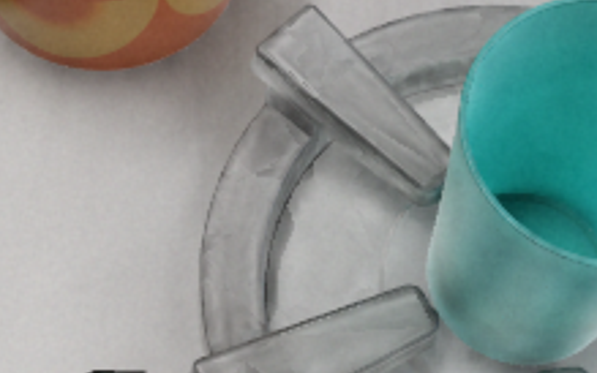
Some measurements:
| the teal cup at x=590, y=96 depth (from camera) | 10.3 in |
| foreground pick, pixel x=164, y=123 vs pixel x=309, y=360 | Pixel x=309, y=360 |
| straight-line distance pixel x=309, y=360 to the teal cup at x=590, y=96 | 2.8 in |
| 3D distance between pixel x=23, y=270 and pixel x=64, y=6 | 2.2 in |
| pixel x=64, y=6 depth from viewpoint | 11.4 in |
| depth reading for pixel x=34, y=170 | 12.0 in |
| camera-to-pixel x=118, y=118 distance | 12.2 in |
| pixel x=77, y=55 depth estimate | 12.1 in |
